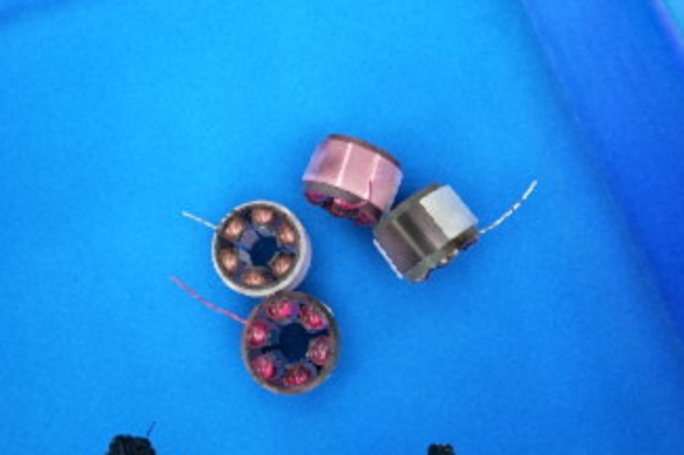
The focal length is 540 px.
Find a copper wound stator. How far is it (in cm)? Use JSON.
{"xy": [275, 225], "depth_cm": 21.0}
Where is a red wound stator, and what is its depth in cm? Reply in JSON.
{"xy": [345, 191], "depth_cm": 19.4}
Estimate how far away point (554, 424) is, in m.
0.20
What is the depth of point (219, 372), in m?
0.21
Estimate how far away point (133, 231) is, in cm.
23.4
